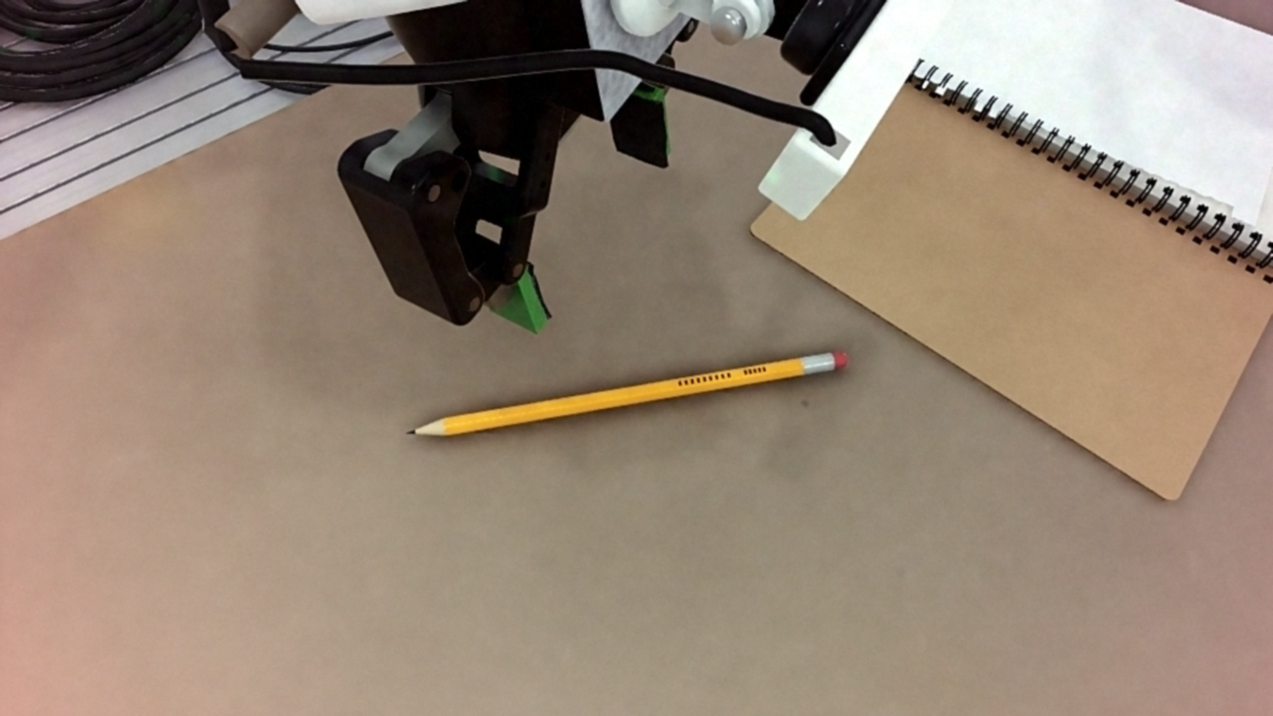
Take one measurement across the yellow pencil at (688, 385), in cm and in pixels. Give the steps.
Real size ~ 18.4 cm
Endpoints: (406, 433), (846, 359)
Size in the image = sqrt((846 - 406)**2 + (433 - 359)**2) = 446 px
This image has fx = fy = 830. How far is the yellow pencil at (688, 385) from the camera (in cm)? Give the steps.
Distance from the camera = focal length * real size / size in the image = 830 * 18.4 / 446 = 34.2 cm
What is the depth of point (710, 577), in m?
0.314
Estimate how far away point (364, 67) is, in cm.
15.7
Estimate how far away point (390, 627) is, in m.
0.303
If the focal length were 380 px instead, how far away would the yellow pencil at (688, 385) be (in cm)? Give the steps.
Distance from the camera = focal length * real size / size in the image = 380 * 18.4 / 446 = 15.7 cm
